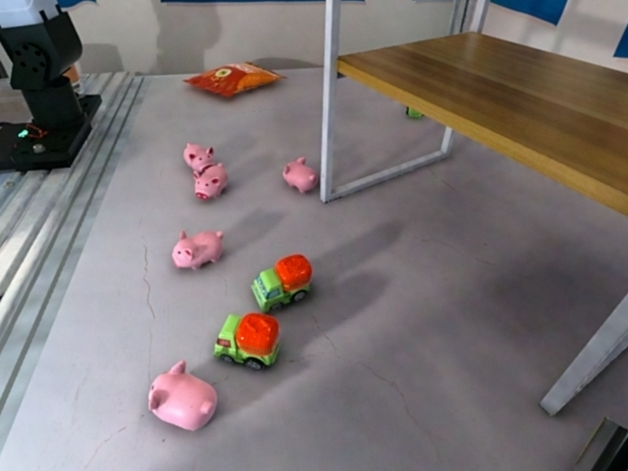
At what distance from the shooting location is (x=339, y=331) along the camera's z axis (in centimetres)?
32.4

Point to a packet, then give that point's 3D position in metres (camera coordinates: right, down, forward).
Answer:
(231, 80), at (-0.153, -0.287, 0.684)

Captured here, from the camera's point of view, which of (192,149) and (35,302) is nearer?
(35,302)

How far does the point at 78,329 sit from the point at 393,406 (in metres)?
0.26

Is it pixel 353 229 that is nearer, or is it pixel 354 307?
pixel 354 307

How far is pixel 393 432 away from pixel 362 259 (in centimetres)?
16.1

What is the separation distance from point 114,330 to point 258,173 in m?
0.26

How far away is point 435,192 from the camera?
47.4 centimetres

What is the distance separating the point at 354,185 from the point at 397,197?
0.05 m

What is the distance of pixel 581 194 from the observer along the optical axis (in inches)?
18.66

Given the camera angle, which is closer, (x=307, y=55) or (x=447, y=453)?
(x=447, y=453)

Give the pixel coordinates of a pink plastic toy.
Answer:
(300,175)

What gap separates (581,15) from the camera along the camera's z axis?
600 mm

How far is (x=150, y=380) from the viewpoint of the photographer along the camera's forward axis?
0.952ft

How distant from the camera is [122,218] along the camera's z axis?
0.43 meters

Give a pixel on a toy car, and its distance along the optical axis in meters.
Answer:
(279, 287), 0.323 meters

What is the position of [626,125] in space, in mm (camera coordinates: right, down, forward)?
(202, -72, 245)

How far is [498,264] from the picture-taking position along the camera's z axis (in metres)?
0.38

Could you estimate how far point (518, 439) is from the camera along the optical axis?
265 mm

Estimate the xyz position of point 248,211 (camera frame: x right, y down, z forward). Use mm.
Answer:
(-76, -29, 441)

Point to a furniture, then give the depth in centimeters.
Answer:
[619,116], 25.5 centimeters
